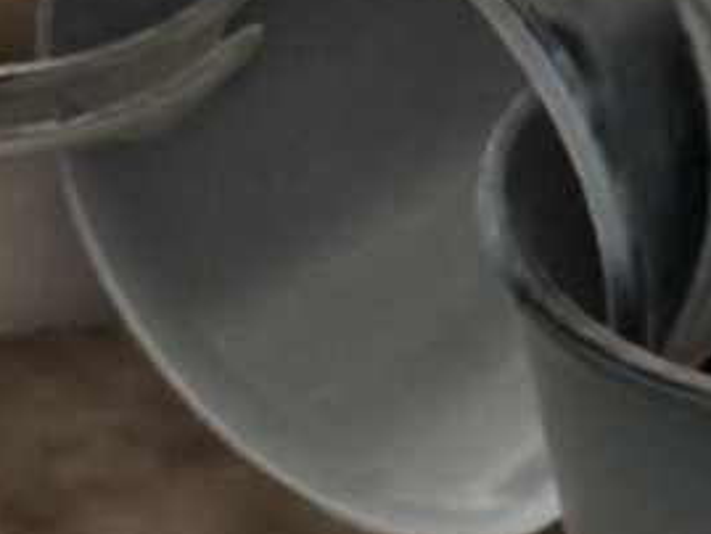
Range to the surface at (273, 56)? (Unit: centimetres)
Answer: approximately 62.7 centimetres
What's the distance from my viewpoint to the surface at (537, 366)? (Unit: centimetres)
Answer: approximately 52.0 centimetres
What's the camera's distance to the surface at (487, 202)? (Unit: centimetres)
Answer: approximately 52.1 centimetres
Compute the depth of the surface at (572, 323) in camera coordinates. (Unit: centimetres)
Answer: approximately 49.5 centimetres
I want to know how far the surface at (281, 281) is from the camera. (Unit: centimetres)
Answer: approximately 62.1 centimetres
